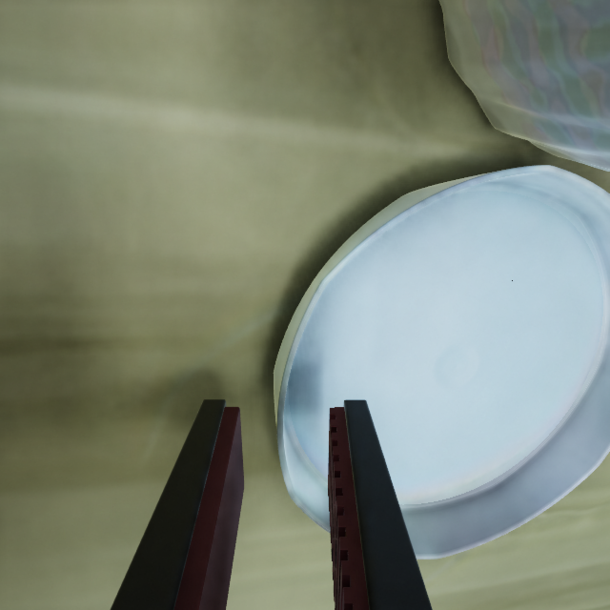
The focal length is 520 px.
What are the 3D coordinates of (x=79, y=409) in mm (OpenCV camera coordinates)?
(-52, 24, 121)

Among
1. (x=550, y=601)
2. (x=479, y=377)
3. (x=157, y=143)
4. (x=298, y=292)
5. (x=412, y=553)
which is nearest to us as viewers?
(x=412, y=553)

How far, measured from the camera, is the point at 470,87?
11.3 centimetres

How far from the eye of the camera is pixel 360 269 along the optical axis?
12.4 centimetres

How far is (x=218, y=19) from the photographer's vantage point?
0.099 metres

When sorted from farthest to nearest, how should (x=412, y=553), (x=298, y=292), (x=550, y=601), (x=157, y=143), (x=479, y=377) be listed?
(x=550, y=601) > (x=479, y=377) > (x=298, y=292) > (x=157, y=143) > (x=412, y=553)

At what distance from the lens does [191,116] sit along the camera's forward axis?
0.104 m

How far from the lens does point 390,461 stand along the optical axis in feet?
0.494

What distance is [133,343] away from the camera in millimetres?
118

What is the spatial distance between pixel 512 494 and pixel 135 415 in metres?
0.117

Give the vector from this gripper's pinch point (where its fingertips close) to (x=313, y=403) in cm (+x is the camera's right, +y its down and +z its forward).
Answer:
(0.6, -0.6, 2.7)

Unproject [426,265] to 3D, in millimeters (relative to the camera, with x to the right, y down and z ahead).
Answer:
(30, -10, 129)

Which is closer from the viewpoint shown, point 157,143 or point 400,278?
point 157,143

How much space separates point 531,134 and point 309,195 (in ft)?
0.156

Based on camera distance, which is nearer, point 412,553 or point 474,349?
point 412,553

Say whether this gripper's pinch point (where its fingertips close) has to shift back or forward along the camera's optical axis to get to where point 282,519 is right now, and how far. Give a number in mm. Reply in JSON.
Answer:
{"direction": "forward", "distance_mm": 43}

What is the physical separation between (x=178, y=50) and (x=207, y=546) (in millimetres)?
87

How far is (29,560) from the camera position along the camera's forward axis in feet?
0.433

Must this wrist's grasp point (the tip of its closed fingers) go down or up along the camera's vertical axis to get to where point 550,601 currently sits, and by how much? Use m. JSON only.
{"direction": "down", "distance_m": 0.086}

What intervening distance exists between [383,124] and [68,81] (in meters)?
0.064

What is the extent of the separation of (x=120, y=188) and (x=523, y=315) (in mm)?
108

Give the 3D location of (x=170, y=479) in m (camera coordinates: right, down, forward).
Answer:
(-0.022, 0.028, 0.085)

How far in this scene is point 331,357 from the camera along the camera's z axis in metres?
0.132

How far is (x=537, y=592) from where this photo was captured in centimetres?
20.1

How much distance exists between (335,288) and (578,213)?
2.68 inches

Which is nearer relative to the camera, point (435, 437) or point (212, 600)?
point (212, 600)

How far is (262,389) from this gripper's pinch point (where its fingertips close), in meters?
0.027
